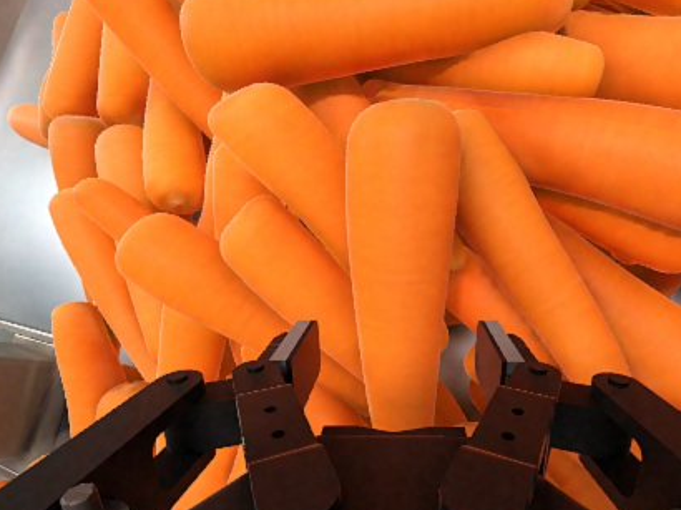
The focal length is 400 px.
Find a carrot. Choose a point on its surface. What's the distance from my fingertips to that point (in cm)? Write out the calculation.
Where the fingertips would meet: at (397, 346), depth ≈ 15.3 cm
Carrot: at (469, 17), depth ≈ 17.4 cm
Forward = object depth - fingertip depth = 17.4 - 15.3 = 2.1 cm
Right of the fingertips ≈ 3.1 cm
Down from the fingertips ≈ -14.0 cm
Distance = √(forward² + right² + down²) = √(2.1² + 3.1² + (-14.0)²) = 14.5 cm
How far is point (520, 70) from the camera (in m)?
0.181
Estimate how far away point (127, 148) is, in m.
0.313
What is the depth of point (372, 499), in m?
0.068
